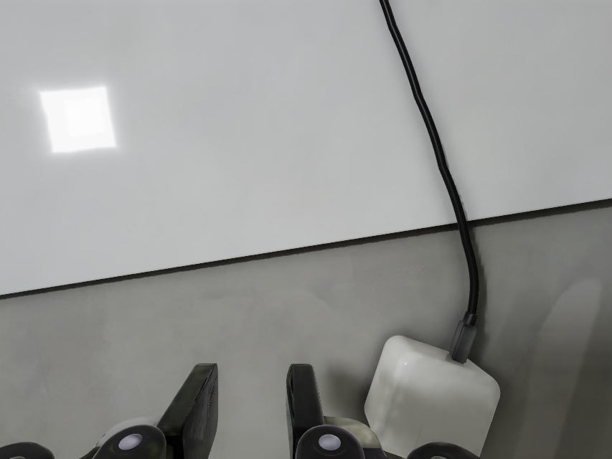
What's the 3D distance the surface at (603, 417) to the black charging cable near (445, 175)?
14.5 cm
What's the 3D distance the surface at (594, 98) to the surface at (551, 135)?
2.6 cm
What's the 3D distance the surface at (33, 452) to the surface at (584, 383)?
22.3 cm
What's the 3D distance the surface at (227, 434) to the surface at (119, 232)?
11.5 cm
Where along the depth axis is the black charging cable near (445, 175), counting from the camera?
15.7 cm
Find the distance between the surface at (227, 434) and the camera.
16.7 cm
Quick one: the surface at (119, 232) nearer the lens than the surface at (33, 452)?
no
